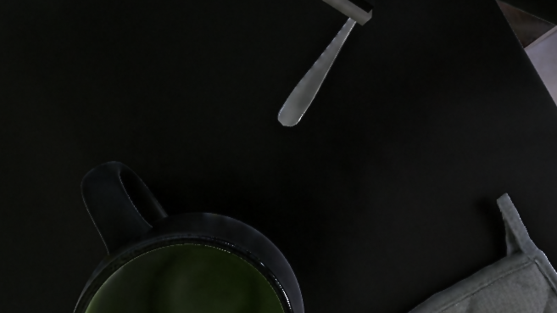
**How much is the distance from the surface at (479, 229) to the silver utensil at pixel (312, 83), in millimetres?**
150 millimetres.

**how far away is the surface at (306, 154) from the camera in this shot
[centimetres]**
29.8 centimetres.

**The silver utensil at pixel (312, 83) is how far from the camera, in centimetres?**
30.0 centimetres.

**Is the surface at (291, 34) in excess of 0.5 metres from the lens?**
No.

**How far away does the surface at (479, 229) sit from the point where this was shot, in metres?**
0.303 metres.

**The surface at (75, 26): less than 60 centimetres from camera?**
Yes.

